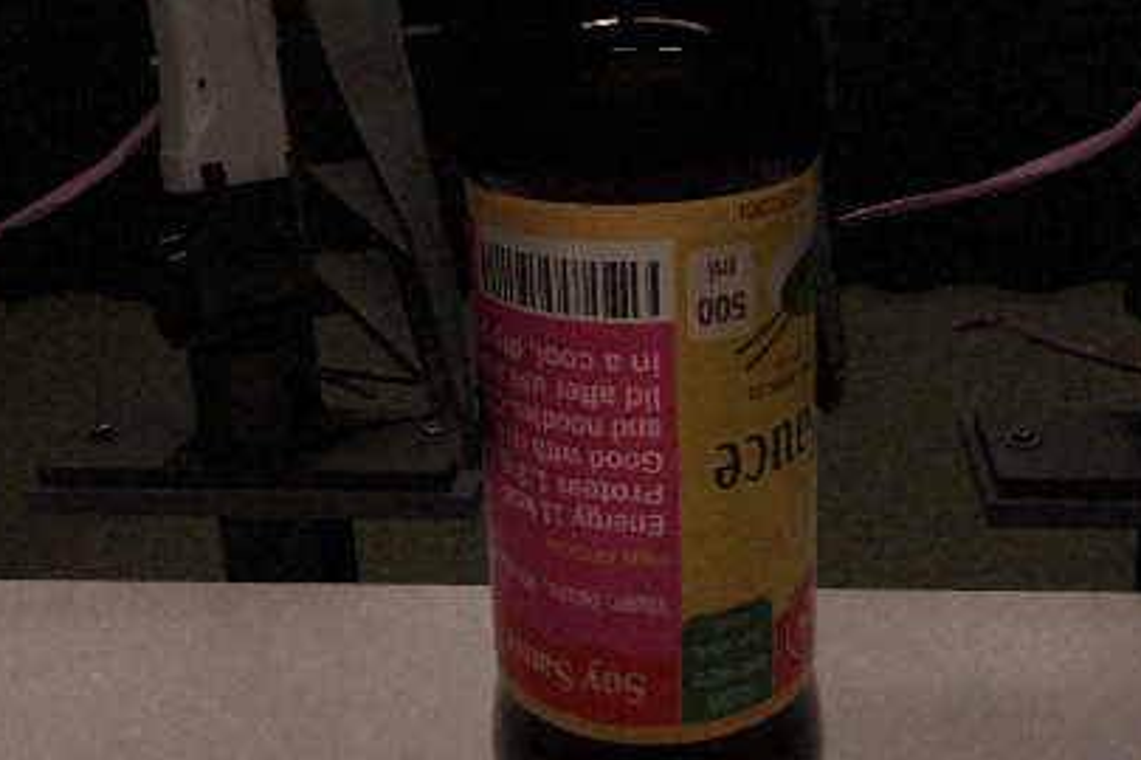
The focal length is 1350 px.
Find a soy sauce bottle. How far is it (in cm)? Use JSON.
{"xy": [601, 443], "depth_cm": 21.6}
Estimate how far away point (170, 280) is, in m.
0.609
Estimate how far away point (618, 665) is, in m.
0.228
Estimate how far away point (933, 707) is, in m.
0.485
